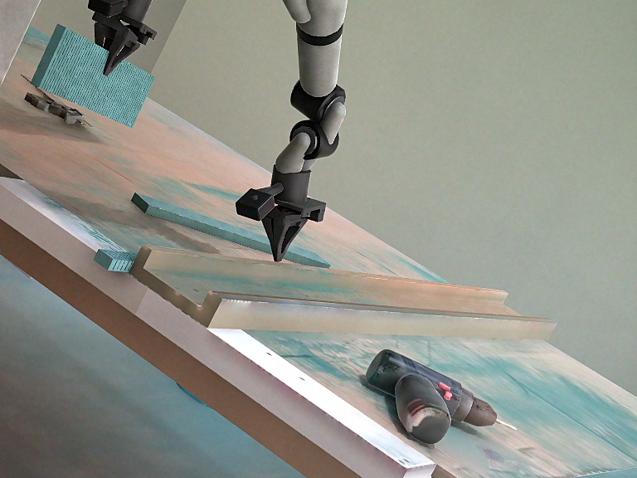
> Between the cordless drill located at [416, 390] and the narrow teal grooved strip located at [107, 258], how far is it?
roughly 0.42 m
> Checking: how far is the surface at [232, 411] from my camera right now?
roughly 1.81 m
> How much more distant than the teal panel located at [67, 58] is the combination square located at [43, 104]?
roughly 0.36 m
